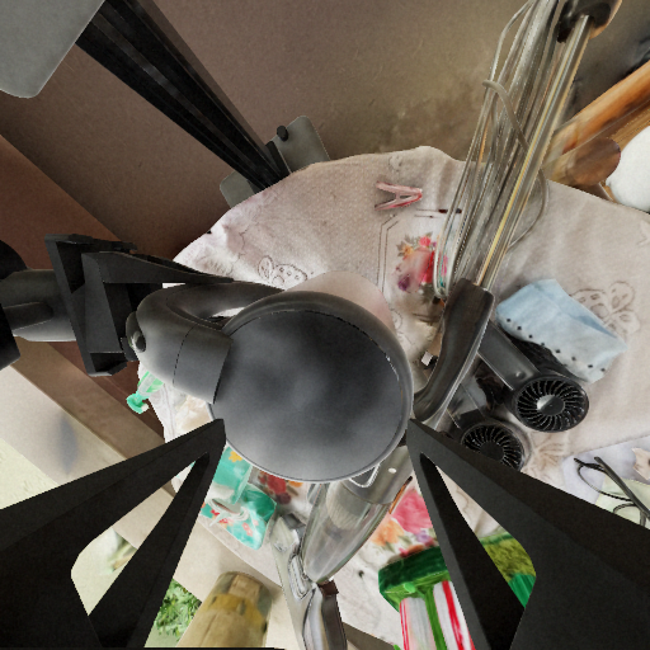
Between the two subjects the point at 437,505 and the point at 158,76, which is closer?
the point at 437,505

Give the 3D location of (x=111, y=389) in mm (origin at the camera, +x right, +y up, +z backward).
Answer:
(-712, -213, -711)

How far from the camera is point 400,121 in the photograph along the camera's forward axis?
36.20 inches

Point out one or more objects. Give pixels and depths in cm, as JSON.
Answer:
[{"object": "pink clip", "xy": [396, 203], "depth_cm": 27.8}, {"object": "black handheld fan", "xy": [536, 390], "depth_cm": 29.2}, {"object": "black eyeglasses", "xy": [603, 479], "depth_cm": 31.7}, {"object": "blue folded cloth", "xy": [580, 330], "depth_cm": 27.3}]

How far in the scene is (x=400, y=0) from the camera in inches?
32.53

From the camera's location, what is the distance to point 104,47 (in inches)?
12.05

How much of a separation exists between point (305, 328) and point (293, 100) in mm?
1335

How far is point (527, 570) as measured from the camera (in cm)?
36.9

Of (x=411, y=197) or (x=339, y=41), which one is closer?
(x=411, y=197)

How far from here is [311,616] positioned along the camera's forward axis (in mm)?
339

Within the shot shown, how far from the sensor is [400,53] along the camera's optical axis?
865mm

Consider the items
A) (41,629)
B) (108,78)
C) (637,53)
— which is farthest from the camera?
(108,78)

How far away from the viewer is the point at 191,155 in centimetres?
109.4

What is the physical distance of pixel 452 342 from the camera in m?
0.252

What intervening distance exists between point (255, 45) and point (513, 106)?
4.274ft

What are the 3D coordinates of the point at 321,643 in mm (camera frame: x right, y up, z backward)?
(-5, -473, -318)

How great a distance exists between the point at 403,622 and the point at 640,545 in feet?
2.136

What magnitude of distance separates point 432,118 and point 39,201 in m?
1.917
